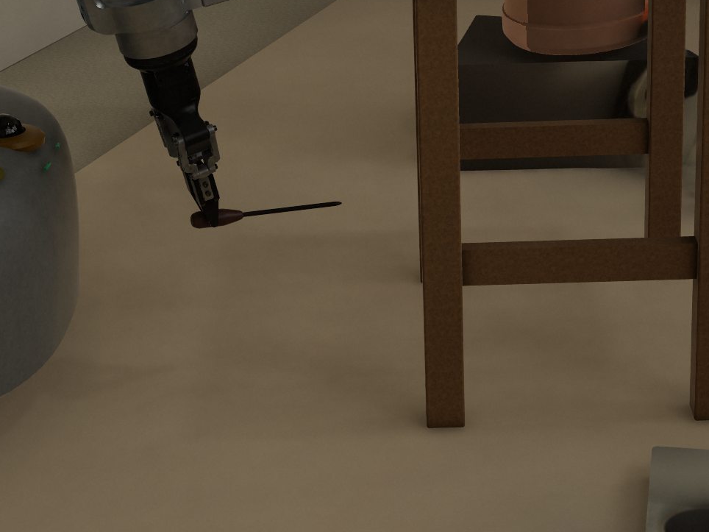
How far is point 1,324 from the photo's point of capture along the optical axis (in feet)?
5.93

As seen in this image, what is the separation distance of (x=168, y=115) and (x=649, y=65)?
0.56 meters

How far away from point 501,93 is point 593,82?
115 millimetres

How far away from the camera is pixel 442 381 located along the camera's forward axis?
6.082 ft

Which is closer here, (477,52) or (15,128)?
(15,128)

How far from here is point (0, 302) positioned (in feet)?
5.91

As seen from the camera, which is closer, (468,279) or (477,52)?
(468,279)

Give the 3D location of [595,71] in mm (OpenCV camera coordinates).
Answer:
(302, -244, 2504)

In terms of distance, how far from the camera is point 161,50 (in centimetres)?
180.2

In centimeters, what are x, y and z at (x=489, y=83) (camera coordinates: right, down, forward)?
(17.0, -23.0, 251.5)

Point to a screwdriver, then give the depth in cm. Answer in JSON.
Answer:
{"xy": [234, 214], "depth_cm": 194.1}

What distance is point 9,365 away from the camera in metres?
1.83

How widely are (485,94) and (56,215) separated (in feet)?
2.54

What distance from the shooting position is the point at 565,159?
2.55 m

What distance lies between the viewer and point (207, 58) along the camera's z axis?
3.11 metres

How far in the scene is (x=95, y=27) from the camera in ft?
5.87

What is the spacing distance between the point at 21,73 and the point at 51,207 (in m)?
1.21

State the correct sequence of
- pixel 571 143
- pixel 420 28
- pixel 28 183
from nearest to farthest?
pixel 420 28 < pixel 28 183 < pixel 571 143
